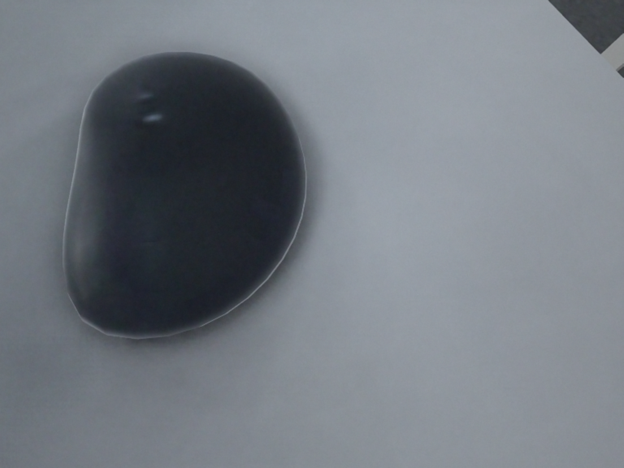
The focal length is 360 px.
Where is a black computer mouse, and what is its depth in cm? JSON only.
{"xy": [155, 238], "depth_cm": 8.8}
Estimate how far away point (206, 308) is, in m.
0.096
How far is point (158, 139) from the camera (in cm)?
9.5
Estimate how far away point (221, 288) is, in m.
0.096
